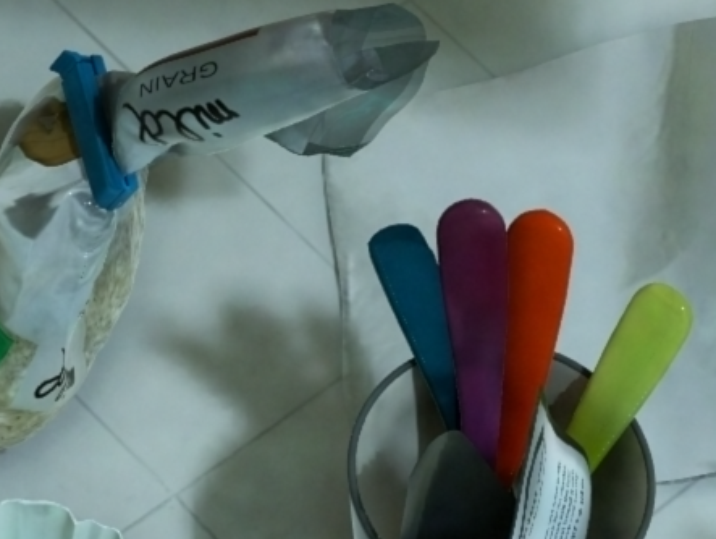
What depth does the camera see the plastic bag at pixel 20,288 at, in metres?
1.068 m
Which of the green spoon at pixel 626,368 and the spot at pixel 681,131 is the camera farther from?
The spot at pixel 681,131
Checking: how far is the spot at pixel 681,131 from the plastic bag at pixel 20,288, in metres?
0.273 m
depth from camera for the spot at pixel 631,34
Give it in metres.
1.240 m
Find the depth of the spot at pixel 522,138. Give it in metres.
1.202 m
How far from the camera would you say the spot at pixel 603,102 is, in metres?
1.215 m
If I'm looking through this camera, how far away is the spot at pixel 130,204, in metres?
1.099 m
